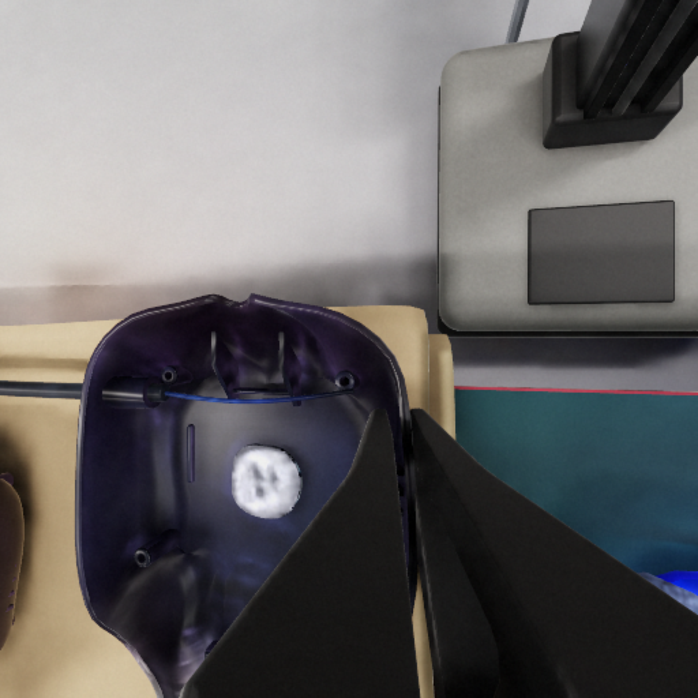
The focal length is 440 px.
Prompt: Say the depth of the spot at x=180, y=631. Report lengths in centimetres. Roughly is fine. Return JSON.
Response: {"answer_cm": 13}

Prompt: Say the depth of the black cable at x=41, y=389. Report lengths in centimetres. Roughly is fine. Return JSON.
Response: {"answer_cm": 14}

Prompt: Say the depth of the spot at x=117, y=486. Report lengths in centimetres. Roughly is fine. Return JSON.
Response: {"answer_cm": 13}

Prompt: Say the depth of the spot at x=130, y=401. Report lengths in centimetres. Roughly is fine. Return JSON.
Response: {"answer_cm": 12}

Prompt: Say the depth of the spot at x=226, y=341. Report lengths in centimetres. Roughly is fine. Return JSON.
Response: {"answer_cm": 13}

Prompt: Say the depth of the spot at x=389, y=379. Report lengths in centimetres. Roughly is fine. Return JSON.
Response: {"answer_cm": 11}

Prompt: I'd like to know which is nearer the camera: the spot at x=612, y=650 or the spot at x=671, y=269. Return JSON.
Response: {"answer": "spot at x=612, y=650"}

